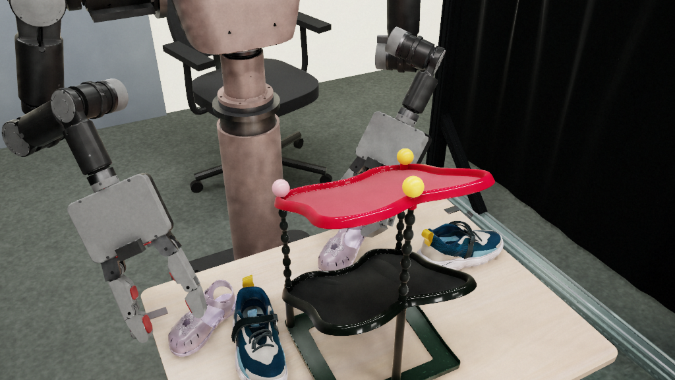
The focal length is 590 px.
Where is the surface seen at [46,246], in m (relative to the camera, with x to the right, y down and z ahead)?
(-1.173, 0.227, 2.368)

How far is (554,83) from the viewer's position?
224.3cm

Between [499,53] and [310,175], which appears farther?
[310,175]

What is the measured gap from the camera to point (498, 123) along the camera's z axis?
8.482 feet

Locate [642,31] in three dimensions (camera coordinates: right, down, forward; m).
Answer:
(0.955, -0.496, 1.839)

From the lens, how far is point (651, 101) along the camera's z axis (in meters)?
1.907

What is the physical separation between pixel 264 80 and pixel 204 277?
0.479 metres

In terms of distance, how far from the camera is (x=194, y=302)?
1027 millimetres

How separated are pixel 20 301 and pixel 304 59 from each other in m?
1.508

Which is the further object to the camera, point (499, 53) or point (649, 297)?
point (499, 53)

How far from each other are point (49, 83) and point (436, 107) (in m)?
1.665

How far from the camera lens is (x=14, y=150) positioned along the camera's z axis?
1.165 metres

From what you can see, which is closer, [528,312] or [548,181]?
[528,312]

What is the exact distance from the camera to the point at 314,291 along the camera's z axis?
1108 mm

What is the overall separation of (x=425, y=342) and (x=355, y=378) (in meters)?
0.163

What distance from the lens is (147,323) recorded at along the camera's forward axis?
1.039 m

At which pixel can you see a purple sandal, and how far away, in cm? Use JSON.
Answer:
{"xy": [188, 328], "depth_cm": 113.4}

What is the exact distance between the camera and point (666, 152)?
1.907 meters
